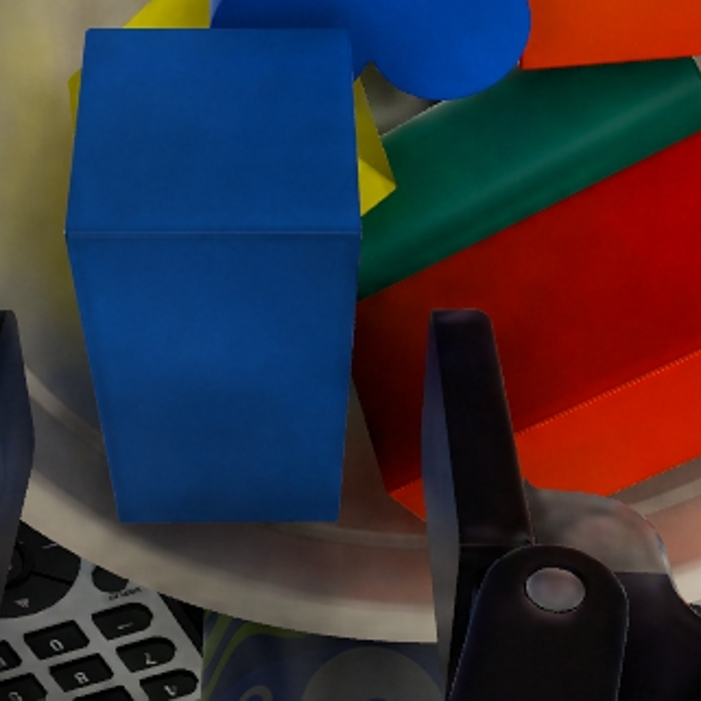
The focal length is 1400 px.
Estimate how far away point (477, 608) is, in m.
0.112
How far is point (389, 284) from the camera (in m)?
0.194
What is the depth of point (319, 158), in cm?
14.1
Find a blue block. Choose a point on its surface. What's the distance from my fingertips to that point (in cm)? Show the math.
Where the fingertips would meet: pixel (222, 361), depth: about 15.9 cm
Blue block: pixel (193, 247), depth: about 13.7 cm
Forward = object depth - fingertip depth = 13.7 - 15.9 = -2.2 cm
Right of the fingertips: about -0.2 cm
Down from the fingertips: about -1.2 cm
Distance = sqrt(forward^2 + right^2 + down^2) = sqrt((-2.2)^2 + (-0.2)^2 + (-1.2)^2) = 2.5 cm
